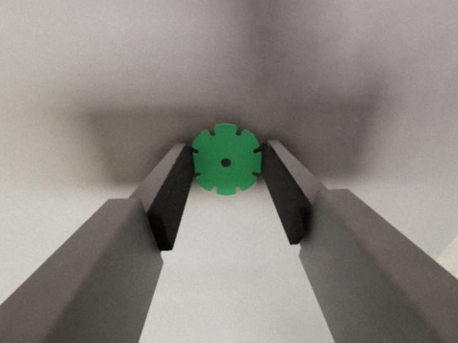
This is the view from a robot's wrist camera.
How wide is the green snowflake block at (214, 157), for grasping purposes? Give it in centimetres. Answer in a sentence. The estimated width of the green snowflake block at (214, 157) is 3.0 centimetres.
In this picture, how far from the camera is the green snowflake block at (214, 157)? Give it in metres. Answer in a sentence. The camera sees the green snowflake block at (214, 157) at a depth of 0.079 metres.
